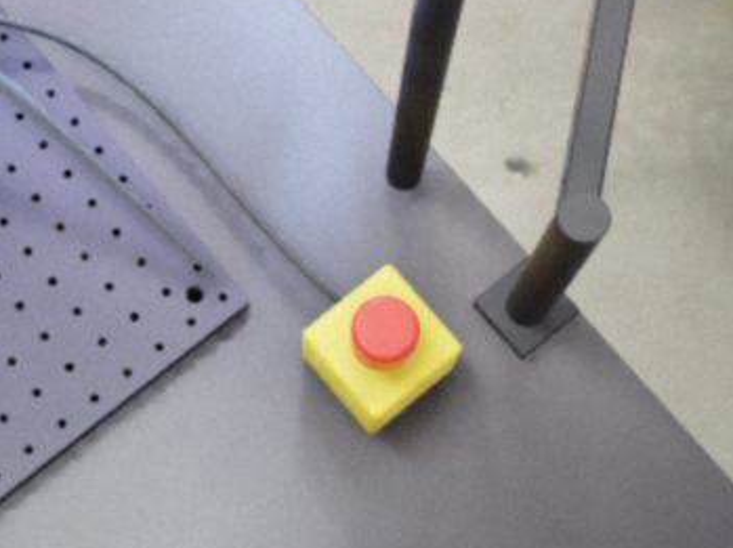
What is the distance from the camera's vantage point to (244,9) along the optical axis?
35.68 inches

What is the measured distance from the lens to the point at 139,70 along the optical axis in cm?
89.0

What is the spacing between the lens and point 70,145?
2.683ft

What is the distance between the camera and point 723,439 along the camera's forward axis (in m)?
1.648

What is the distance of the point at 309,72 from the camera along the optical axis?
0.895m

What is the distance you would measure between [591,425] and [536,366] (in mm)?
51

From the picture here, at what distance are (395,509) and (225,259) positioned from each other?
194mm

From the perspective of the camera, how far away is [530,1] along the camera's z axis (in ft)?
5.931

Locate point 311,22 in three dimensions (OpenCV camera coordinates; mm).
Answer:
(-37, -169, 906)

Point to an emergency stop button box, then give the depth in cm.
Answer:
(393,330), 75.9 cm

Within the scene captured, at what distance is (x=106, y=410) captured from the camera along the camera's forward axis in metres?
0.810

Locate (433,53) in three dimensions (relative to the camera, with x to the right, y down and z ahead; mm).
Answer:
(34, -111, 685)

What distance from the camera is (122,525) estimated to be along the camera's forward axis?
803mm
